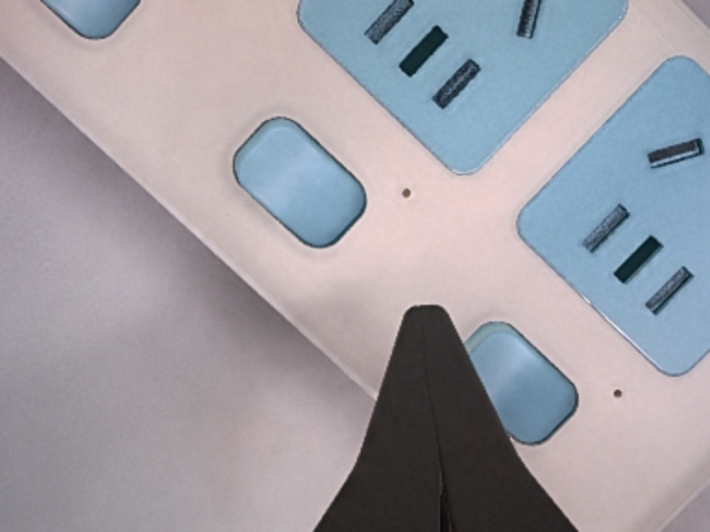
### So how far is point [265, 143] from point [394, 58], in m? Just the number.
0.021

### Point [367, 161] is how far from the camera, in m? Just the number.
0.139

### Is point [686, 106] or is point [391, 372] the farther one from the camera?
point [686, 106]

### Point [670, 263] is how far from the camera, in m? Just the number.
0.140

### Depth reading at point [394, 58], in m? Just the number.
0.137

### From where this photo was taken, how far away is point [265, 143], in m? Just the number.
0.135

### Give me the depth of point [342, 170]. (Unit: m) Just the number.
0.138

